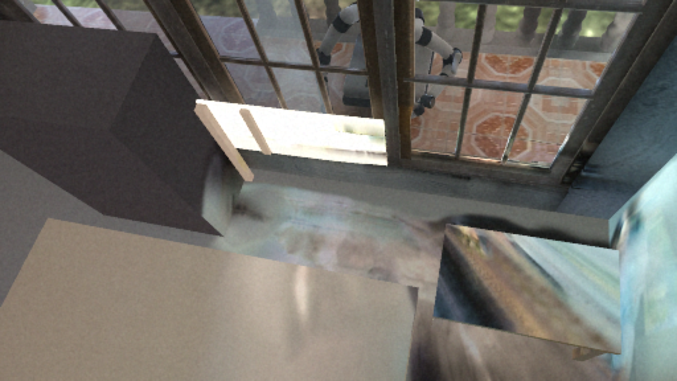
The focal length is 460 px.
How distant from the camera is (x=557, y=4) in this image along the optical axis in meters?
1.32

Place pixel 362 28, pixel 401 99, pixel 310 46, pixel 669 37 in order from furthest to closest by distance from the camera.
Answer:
1. pixel 401 99
2. pixel 310 46
3. pixel 362 28
4. pixel 669 37

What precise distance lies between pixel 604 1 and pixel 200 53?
1453 millimetres

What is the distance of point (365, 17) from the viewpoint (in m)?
1.54

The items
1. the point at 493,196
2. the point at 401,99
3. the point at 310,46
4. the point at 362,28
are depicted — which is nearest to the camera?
the point at 362,28

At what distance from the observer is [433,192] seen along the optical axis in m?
2.51

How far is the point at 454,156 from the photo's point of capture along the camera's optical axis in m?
2.23

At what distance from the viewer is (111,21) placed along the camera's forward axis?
187.4 cm

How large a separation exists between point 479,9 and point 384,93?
51.9 cm

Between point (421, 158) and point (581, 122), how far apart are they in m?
0.74

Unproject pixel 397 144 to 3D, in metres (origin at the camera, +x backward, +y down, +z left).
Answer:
(-2.172, -0.213, -0.275)

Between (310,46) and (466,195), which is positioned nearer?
(310,46)

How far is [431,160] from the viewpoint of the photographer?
2304 mm

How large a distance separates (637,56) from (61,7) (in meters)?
2.10

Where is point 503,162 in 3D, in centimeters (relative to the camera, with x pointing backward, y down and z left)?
(-216.5, -13.2, -76.7)

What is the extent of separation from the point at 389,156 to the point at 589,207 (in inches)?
39.56

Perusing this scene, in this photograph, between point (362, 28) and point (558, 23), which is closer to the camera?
point (558, 23)

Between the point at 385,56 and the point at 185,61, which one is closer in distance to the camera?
the point at 385,56

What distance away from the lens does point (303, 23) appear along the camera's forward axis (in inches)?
64.28

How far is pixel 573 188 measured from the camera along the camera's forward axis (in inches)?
84.41

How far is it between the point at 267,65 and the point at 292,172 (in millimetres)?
890

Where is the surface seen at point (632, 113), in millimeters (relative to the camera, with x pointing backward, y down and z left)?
(-1595, -265, -1010)

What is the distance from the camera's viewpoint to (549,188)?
220.9cm
